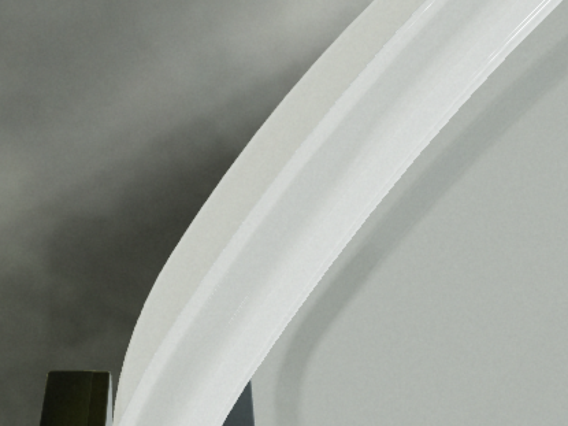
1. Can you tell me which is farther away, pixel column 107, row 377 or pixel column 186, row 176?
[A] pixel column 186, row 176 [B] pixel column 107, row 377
A
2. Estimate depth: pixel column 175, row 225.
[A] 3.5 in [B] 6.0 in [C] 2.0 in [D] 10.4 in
D
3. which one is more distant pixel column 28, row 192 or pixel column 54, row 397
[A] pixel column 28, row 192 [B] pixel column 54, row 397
A
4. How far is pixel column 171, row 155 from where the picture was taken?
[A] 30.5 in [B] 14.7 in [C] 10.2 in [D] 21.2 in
C
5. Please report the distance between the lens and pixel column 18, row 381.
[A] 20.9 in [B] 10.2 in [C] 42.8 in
B
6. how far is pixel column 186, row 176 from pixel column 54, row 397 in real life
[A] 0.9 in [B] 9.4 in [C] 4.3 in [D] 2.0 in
C
